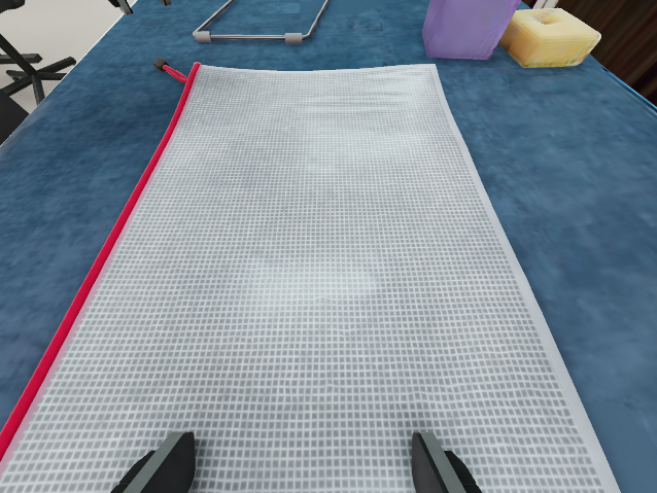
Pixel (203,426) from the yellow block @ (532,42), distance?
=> about 16.8 inches
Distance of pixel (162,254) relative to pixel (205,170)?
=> about 2.8 inches
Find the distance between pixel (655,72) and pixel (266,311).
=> about 20.8 inches
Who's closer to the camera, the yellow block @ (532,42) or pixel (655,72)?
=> the yellow block @ (532,42)
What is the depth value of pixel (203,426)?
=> about 3.9 inches
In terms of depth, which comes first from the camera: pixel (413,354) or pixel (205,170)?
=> pixel (413,354)
